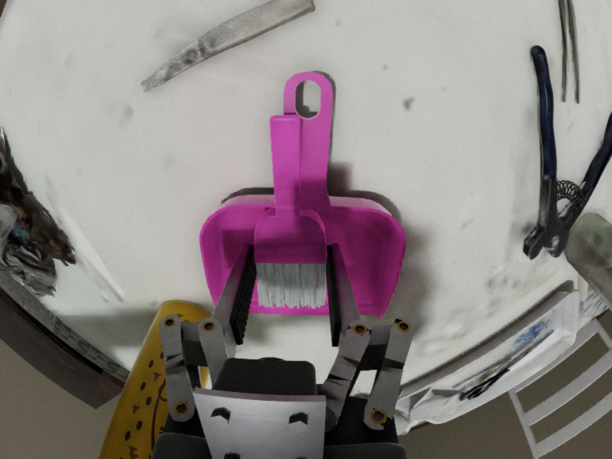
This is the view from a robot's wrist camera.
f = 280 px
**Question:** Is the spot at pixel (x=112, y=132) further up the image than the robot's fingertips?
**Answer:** yes

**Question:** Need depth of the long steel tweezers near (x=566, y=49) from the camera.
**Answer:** about 0.102 m

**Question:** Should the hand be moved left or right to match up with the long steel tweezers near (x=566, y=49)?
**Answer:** right

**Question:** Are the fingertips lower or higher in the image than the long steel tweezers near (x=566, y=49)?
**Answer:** lower

